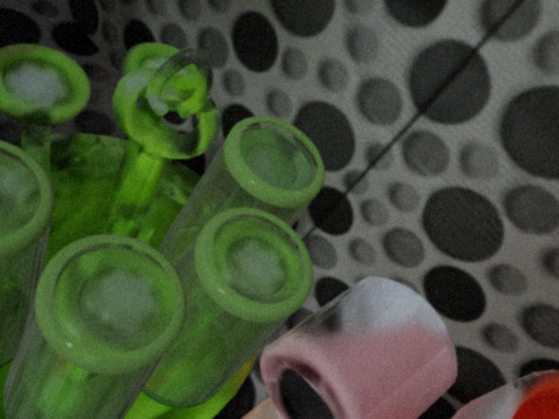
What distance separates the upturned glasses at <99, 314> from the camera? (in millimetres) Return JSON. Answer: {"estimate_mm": 192}
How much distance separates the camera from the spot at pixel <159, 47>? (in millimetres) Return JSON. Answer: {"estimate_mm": 292}
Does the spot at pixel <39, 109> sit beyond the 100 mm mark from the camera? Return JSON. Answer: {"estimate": true}
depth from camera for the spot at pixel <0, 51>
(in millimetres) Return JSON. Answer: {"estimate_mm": 245}
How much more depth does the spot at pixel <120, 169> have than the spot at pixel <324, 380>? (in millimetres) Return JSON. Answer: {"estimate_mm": 140}
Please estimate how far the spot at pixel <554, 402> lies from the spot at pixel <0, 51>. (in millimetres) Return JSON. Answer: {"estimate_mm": 253}
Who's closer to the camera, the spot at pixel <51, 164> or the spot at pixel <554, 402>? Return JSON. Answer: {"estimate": "spot at pixel <554, 402>"}
